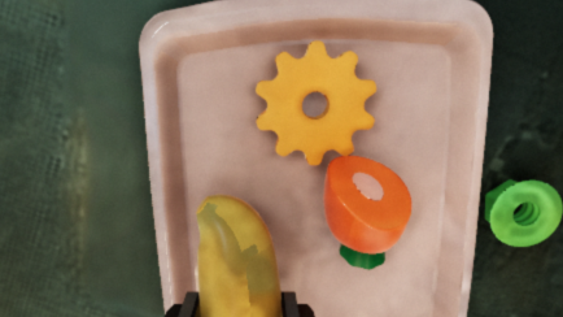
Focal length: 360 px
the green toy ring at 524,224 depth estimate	7.0 in
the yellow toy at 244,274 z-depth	5.4 in
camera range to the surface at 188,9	5.8 in
